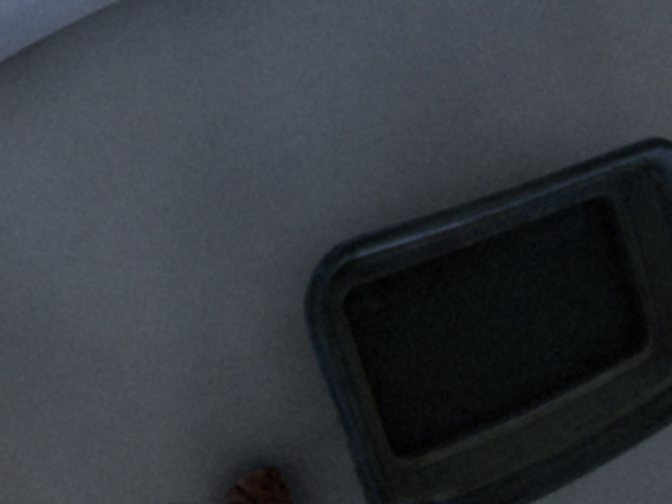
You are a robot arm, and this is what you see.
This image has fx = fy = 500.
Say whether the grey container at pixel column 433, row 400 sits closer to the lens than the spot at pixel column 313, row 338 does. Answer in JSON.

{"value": false}

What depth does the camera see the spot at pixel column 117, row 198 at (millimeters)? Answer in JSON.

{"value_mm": 210}

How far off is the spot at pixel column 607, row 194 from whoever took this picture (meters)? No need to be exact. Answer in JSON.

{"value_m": 0.21}

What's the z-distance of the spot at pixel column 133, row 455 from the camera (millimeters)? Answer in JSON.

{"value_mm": 202}

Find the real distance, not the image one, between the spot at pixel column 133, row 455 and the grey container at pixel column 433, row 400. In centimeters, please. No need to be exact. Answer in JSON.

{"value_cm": 14}

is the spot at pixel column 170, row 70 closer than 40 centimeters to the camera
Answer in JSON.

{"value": true}

